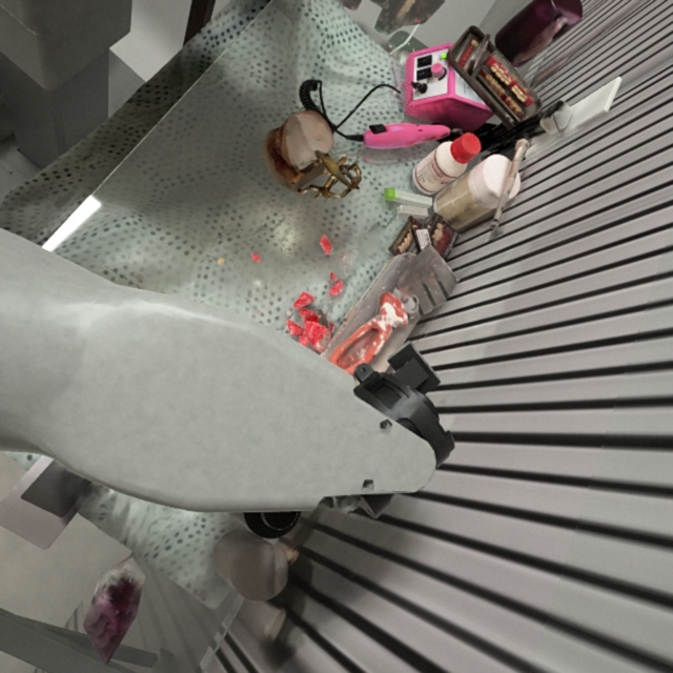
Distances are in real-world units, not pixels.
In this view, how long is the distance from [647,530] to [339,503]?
0.155m

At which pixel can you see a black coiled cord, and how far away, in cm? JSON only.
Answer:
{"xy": [304, 96], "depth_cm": 63.4}

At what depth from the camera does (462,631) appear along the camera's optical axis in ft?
1.015

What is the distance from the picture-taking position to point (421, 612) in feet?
1.128

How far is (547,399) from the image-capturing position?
0.374 metres

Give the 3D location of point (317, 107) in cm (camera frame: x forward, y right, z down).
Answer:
(63.9, -2.4, -28.3)

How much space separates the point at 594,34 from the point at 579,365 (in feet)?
2.169

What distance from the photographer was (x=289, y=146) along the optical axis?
0.557 m

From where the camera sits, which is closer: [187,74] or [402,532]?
[402,532]

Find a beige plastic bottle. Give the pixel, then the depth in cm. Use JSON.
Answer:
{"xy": [453, 206], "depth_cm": 66.8}

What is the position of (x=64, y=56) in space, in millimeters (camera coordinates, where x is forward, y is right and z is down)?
(668, -351, -362)

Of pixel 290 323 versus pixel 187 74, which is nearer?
pixel 290 323

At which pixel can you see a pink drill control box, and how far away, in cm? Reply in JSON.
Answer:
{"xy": [436, 79], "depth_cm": 69.0}

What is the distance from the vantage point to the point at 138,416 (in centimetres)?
21.8

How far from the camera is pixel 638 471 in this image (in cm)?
28.3

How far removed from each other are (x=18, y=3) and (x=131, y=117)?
0.497 feet

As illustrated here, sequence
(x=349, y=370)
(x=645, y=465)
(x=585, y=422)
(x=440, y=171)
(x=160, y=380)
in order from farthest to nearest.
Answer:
(x=440, y=171), (x=349, y=370), (x=585, y=422), (x=645, y=465), (x=160, y=380)

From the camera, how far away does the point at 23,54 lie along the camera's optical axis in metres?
0.656

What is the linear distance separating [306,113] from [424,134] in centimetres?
19.0

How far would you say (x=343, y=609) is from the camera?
41.0 cm
